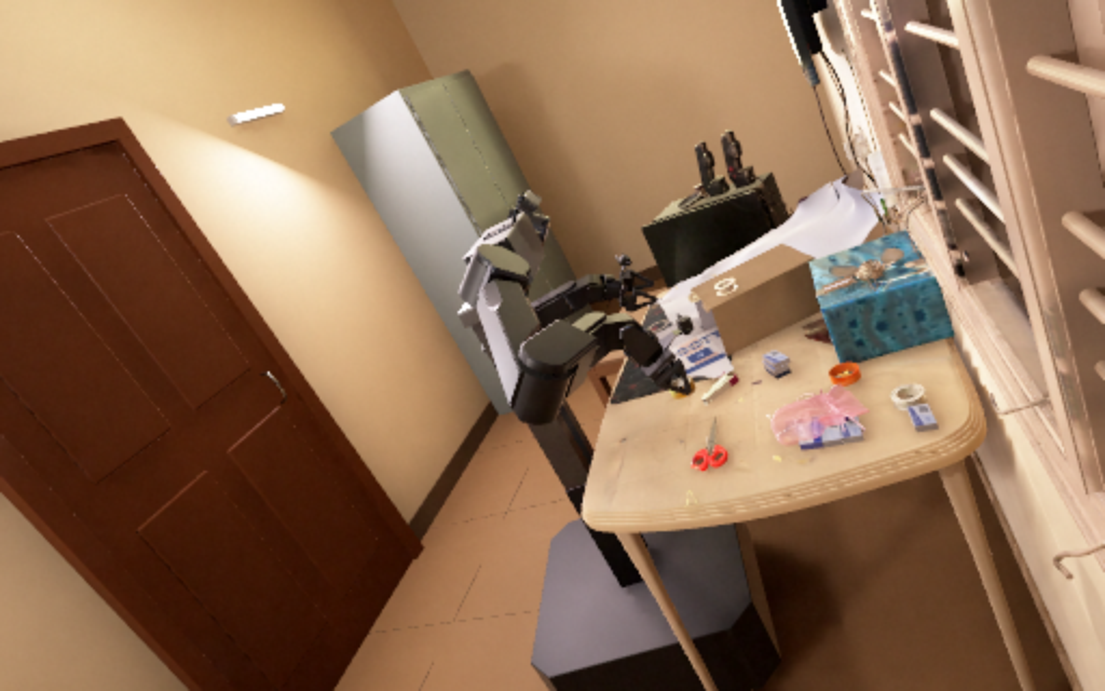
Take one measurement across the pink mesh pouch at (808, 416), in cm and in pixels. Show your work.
Actual span ~ 16.6 cm
Edges: (770, 423), (864, 406)
Span in pixels = sqrt((864 - 770)**2 + (423 - 406)**2) = 96 px
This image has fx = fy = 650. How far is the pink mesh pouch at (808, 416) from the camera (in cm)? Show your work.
Distance = focal length * actual span / span in pixels = 650 * 16.6 / 96 = 112.4 cm
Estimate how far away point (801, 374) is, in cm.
136.7
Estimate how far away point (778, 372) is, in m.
1.382
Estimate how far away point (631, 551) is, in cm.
137.5
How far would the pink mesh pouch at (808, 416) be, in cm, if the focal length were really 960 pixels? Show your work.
Distance = focal length * actual span / span in pixels = 960 * 16.6 / 96 = 166.0 cm
